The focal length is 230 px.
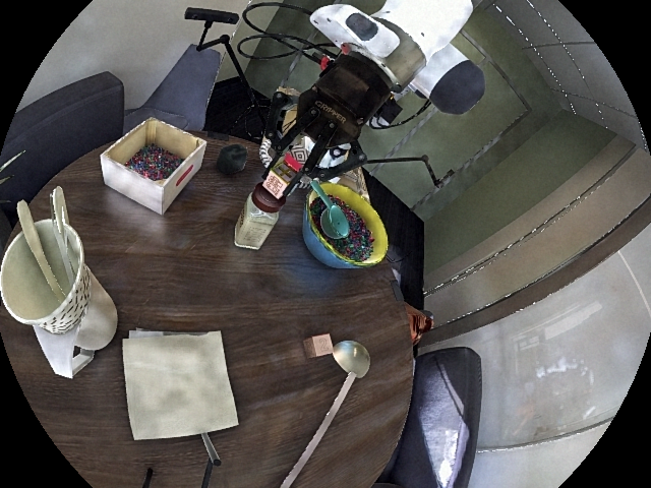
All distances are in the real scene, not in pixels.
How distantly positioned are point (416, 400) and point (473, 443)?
0.46 metres

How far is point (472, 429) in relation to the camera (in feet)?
2.50

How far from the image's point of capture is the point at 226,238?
33.9 centimetres

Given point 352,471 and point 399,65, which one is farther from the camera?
point 352,471

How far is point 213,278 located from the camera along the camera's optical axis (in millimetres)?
296

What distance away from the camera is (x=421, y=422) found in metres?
0.93

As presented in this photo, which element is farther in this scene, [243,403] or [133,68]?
[133,68]

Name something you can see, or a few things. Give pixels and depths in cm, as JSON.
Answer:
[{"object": "yellow bowl", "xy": [375, 221], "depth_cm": 46.4}, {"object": "glass spice jar", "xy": [249, 218], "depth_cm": 29.0}, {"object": "wooden letter block", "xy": [279, 182], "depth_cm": 26.5}, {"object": "light wooden box", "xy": [137, 187], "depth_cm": 25.0}, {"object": "white napkin", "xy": [170, 380], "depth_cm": 18.7}, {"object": "white mug", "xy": [104, 319], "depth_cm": 14.6}]

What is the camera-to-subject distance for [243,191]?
0.41m

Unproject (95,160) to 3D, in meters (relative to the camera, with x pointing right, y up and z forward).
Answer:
(-0.409, 0.149, 0.247)

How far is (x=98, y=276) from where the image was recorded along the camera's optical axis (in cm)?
19.6

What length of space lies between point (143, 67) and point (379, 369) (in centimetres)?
196.2

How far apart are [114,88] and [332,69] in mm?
1346

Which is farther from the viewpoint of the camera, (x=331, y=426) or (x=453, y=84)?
(x=331, y=426)

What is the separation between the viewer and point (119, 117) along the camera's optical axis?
0.79 metres

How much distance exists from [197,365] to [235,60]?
1.07m

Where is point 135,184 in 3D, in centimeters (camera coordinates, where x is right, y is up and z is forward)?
(-27.0, 8.5, 24.6)

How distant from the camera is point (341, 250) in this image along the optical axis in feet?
1.30
